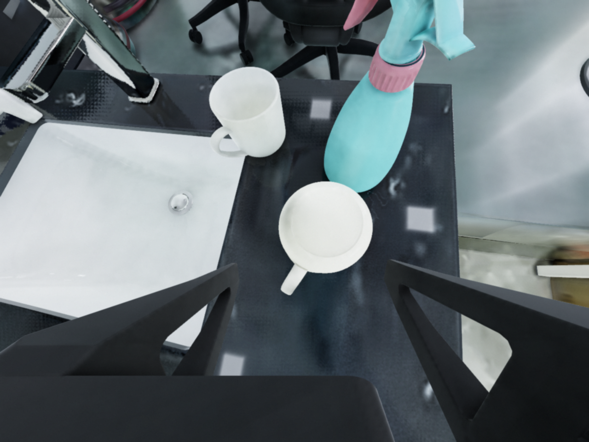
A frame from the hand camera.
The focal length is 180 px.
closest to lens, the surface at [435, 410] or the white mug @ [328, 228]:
the white mug @ [328, 228]
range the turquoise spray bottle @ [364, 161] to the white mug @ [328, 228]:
3.3 in
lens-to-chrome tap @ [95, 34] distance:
9.3 in
